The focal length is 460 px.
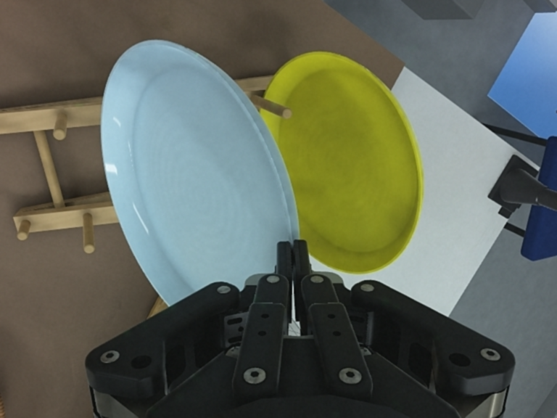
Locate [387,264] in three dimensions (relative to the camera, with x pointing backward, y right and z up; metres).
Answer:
(-0.359, 0.085, -0.043)

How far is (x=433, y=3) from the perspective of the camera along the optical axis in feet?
4.166

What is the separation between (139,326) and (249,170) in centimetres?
11.5

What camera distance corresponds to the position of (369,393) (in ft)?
0.387

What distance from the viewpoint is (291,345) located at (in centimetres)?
14.3

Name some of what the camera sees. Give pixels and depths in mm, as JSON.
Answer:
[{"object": "wooden plate rack", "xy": [20, 118], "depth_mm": 404}]

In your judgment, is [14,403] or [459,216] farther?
[459,216]

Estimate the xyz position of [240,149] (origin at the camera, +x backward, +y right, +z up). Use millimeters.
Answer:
(-244, -20, 31)

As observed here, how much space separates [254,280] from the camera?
0.187 meters

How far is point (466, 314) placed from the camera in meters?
1.993

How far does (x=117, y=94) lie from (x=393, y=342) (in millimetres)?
231

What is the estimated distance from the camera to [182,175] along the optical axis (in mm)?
293

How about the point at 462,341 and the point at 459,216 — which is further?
the point at 459,216

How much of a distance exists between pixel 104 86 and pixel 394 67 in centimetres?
33.9

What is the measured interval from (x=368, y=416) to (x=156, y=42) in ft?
0.703

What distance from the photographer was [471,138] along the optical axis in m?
0.657

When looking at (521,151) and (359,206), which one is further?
(521,151)

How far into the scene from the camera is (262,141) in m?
0.206
